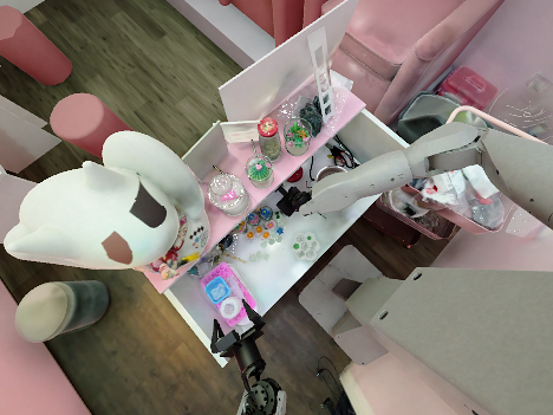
[request] Tell which is farther away: pixel (176, 88) or pixel (282, 53). Answer in JSON.
[reply] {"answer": "pixel (176, 88)"}
[request] Tell which is farther away: pixel (201, 99) or pixel (236, 395). Answer in JSON.
[reply] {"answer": "pixel (201, 99)"}
[request] Tell which is farther away: pixel (195, 358) or pixel (467, 335). Answer in JSON.
[reply] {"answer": "pixel (195, 358)"}
[request] please estimate depth for pixel (47, 264)
[centimeters] Answer in JSON.
[reply] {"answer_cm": 178}
